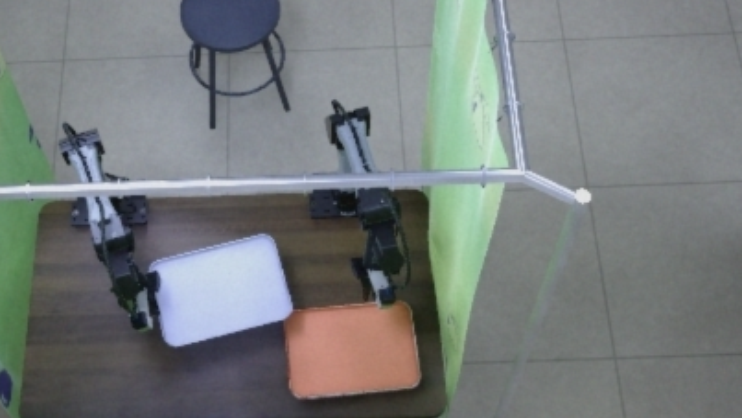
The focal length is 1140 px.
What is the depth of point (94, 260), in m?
2.918
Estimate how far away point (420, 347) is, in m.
2.769
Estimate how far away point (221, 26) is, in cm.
359.5
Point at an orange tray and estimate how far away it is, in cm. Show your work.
Location: (347, 336)
Edge pixels: (287, 354), (414, 343)
Apparent size = √((414 - 287)² + (354 - 343)²) = 127 px
True size ≈ 30.7 cm
Distance from the camera = focal length × true size / apparent size = 1140 × 30.7 / 127 = 275.6 cm
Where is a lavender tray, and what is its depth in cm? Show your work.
Location: (201, 293)
Edge pixels: (158, 305), (283, 274)
Apparent size = √((283 - 158)² + (305 - 274)²) = 129 px
True size ≈ 30.3 cm
Distance from the camera = focal length × true size / apparent size = 1140 × 30.3 / 129 = 267.8 cm
